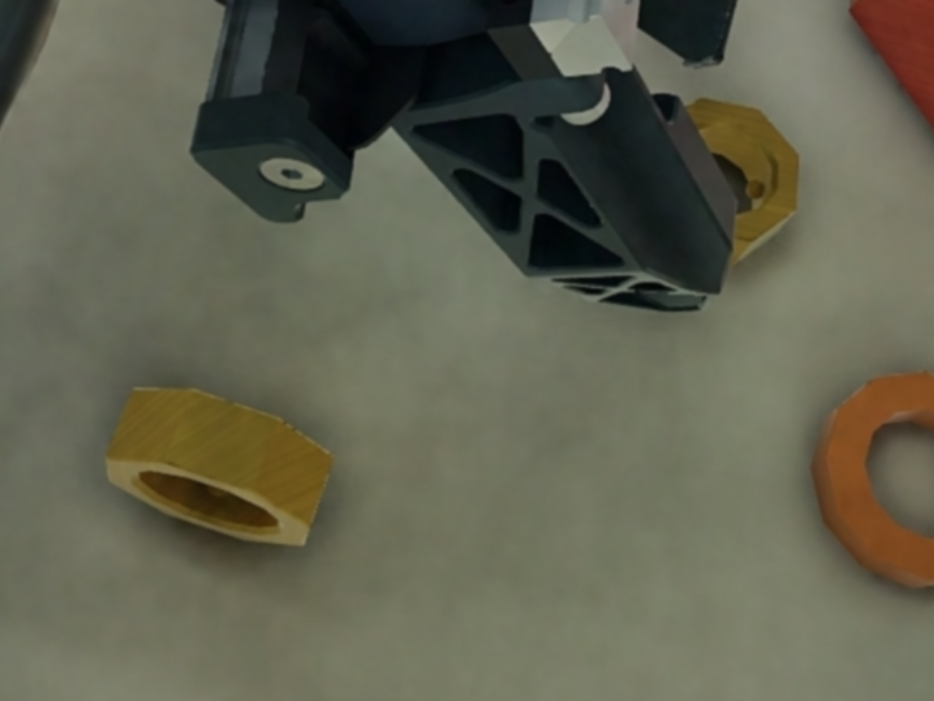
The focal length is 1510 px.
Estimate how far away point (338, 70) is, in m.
0.145
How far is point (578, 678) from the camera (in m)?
0.209
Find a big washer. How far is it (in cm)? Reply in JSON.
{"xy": [889, 547], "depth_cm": 21.6}
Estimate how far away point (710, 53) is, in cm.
22.4
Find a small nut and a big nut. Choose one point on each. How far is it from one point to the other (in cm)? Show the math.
Small nut: at (747, 151), depth ~ 23.6 cm
Big nut: at (178, 454), depth ~ 18.2 cm
Difference in the image plane ~ 8.9 cm
Depth difference = 23.6 - 18.2 = 5.4 cm
Straight-line distance = sqrt(difference in the image plane**2 + depth difference**2) = sqrt(8.9**2 + 5.4**2) = 10.4 cm
